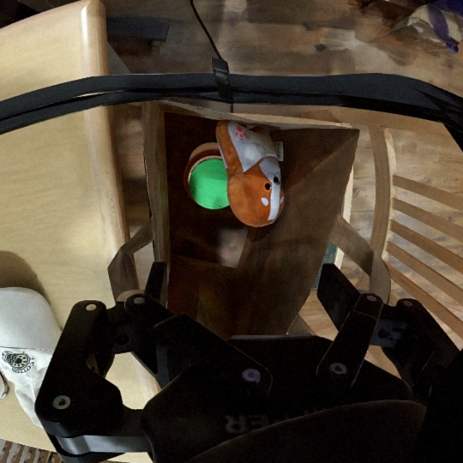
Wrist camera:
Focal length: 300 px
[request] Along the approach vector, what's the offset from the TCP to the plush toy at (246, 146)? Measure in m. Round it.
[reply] ~0.20 m
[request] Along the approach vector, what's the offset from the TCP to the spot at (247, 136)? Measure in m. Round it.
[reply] ~0.21 m
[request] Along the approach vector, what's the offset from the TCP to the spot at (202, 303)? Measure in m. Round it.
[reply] ~0.18 m
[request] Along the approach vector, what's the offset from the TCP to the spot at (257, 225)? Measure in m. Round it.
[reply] ~0.19 m
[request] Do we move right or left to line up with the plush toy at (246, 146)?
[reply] right
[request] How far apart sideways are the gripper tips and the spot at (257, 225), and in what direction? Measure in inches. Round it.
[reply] right 2 in
